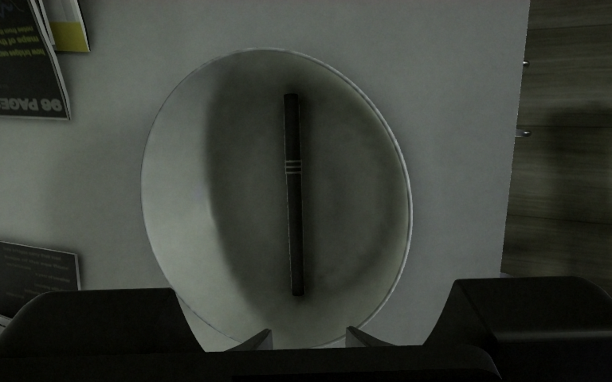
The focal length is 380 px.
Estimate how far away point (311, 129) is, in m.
0.259
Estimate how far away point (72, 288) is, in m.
0.379
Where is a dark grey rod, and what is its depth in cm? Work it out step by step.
Location: (297, 263)
Endpoints: (293, 174), (297, 296)
Size in the image = √((297 − 293)² + (296 − 174)²) = 122 px
Real size ≈ 8.3 cm
Distance = focal length × real size / size in the image = 380 × 8.3 / 122 = 25.9 cm
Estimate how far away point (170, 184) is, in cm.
26.1
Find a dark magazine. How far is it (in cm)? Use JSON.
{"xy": [41, 7], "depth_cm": 32.3}
